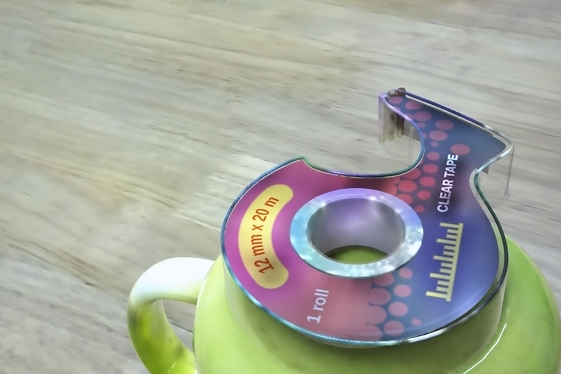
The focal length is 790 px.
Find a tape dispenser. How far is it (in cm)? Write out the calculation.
Location: (454, 233)
Endpoints: (220, 233), (507, 246)
Apparent span = √((507 − 220)² + (246 − 233)²) = 287 px
Actual span ≈ 6.2 cm
Depth = focal length × actual span / apparent span = 790 × 6.2 / 287 = 17.1 cm
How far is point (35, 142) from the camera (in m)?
0.399
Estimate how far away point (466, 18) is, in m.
0.452
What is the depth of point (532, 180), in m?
0.339
